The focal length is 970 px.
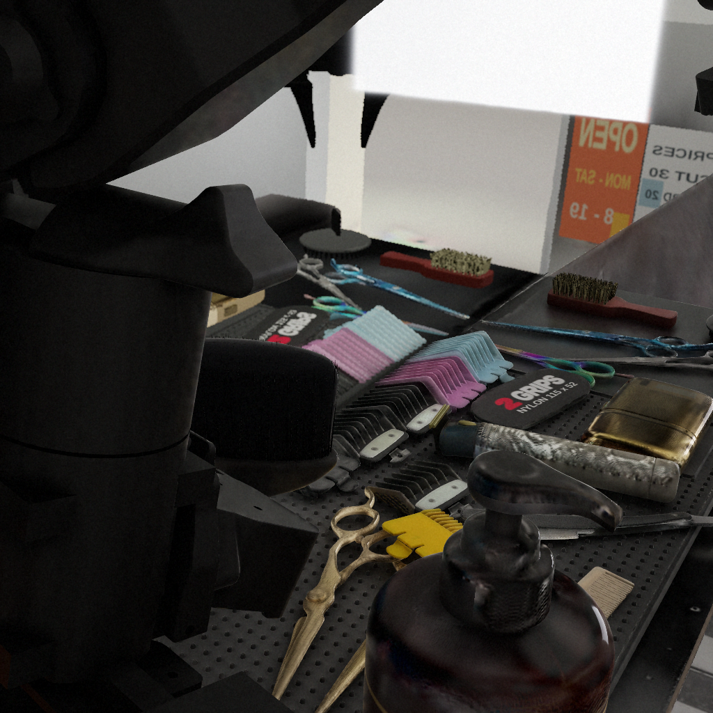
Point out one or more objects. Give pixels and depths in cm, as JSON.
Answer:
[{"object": "yellow clipper guard", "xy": [439, 525], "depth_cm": 54.4}, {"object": "black clipper guard", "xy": [415, 494], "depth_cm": 59.0}, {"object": "gold foil shaver", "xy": [642, 397], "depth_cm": 68.0}]

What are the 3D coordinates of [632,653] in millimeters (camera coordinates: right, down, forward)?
(137, 147, 481)

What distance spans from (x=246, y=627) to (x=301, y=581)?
0.152 feet

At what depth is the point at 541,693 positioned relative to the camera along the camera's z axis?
0.840ft

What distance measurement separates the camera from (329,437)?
47.8cm

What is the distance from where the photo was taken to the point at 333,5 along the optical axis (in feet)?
0.617

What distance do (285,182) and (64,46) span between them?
0.394 metres

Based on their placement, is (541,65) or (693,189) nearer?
(541,65)

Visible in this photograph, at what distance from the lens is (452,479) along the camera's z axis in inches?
23.76

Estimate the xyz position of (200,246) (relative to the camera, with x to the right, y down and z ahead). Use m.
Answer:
(-0.036, -0.025, 0.224)

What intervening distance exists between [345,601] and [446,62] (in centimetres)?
41.1

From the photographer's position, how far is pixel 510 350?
0.814m

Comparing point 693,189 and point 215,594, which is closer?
point 215,594

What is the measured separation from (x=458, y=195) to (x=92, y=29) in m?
0.617

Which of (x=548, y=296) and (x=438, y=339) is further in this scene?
(x=548, y=296)

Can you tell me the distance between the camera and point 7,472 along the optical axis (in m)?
0.238

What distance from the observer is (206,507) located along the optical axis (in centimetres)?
27.4

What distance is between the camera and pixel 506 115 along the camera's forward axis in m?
0.834
